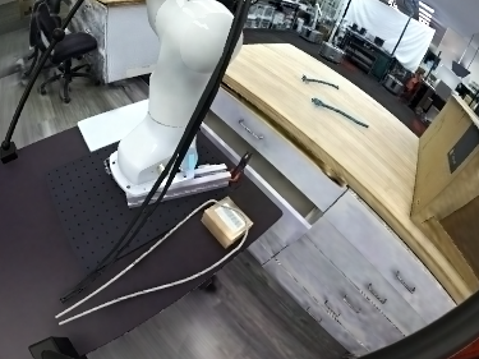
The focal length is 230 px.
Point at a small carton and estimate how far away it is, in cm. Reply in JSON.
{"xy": [226, 233], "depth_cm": 48.4}
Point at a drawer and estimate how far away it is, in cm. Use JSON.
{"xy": [346, 335], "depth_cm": 75.9}
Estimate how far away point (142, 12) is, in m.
1.70
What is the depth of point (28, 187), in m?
0.48
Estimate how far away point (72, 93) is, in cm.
187.9
